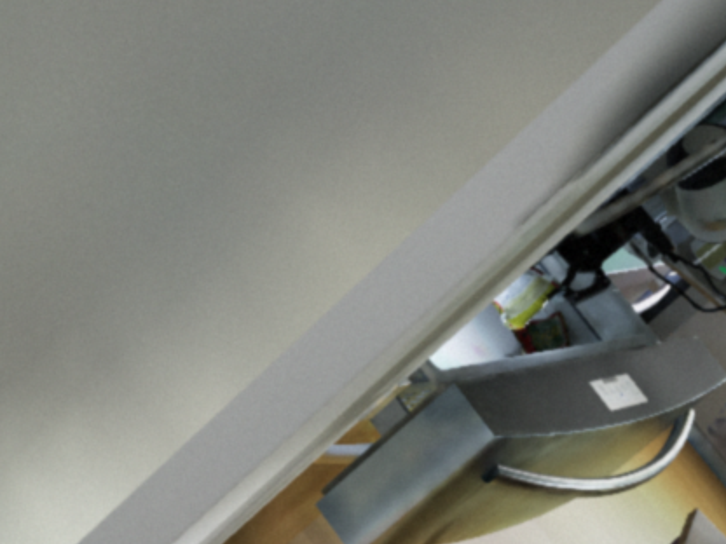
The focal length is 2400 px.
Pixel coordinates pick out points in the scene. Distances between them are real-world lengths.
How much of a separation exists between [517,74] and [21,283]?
55.9 centimetres

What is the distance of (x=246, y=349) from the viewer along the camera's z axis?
7.409 ft

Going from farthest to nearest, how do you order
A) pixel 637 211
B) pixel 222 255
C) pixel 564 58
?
pixel 637 211
pixel 222 255
pixel 564 58

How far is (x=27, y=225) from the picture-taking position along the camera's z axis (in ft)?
7.722

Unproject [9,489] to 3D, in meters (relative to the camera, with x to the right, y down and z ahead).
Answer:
(-0.351, 0.216, 2.381)

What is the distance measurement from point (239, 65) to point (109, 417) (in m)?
0.369

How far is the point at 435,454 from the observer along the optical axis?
2.784m

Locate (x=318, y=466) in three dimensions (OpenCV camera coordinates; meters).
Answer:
(-0.063, 0.275, 3.390)

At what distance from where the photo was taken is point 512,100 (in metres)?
2.130

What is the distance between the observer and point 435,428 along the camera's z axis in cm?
278.3

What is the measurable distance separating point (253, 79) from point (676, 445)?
131.2cm

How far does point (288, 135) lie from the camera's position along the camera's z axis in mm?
2226

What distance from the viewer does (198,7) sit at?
225.8 cm

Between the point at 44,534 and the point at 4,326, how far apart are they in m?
0.209

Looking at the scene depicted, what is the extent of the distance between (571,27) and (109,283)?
0.529 meters

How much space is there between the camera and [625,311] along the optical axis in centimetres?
355.4

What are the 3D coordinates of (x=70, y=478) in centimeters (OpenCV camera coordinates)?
(-28.7, 20.3, 235.0)

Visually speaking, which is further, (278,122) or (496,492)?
(496,492)

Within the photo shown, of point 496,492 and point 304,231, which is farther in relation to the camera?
point 496,492

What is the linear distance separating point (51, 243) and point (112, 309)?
0.093 meters

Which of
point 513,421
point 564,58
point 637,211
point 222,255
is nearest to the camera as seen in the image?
point 564,58

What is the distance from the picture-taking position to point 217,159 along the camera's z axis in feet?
7.412

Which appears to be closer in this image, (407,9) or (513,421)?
(407,9)
